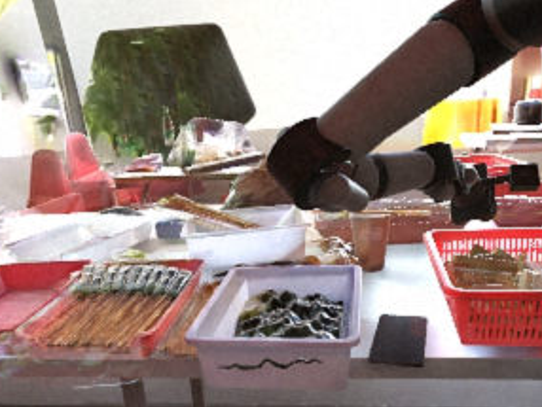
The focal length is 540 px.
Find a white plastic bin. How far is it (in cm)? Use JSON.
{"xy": [326, 373], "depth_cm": 74.3}
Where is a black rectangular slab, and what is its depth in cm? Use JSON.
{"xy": [406, 349], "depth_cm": 84.2}
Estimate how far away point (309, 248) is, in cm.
141.1
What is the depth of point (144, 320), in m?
0.946
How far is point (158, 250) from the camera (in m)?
1.520
